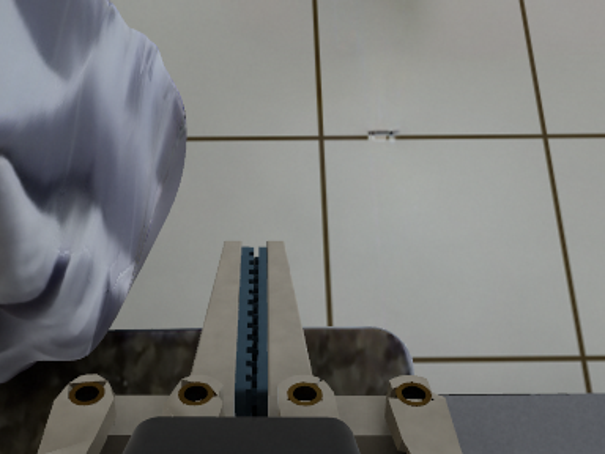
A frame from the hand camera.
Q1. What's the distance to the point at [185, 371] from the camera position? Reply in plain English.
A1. Looking through the camera, the point at [185, 371] is about 0.38 metres away.

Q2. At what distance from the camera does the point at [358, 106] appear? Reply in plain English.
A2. Measured from the camera, the point at [358, 106] is 1.44 metres away.

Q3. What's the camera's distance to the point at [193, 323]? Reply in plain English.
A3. The camera is separated from the point at [193, 323] by 1.26 metres.

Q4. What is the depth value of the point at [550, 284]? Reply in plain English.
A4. Looking through the camera, the point at [550, 284] is about 1.32 metres away.

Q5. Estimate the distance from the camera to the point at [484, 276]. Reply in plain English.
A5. The point at [484, 276] lies at roughly 1.32 metres from the camera.

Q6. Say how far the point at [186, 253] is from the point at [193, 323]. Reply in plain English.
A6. The point at [193, 323] lies at a distance from the point at [186, 253] of about 0.13 metres.

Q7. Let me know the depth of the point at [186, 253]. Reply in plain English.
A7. The point at [186, 253] has a depth from the camera of 1.31 metres.

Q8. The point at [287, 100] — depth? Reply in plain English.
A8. The distance from the camera to the point at [287, 100] is 1.43 metres.

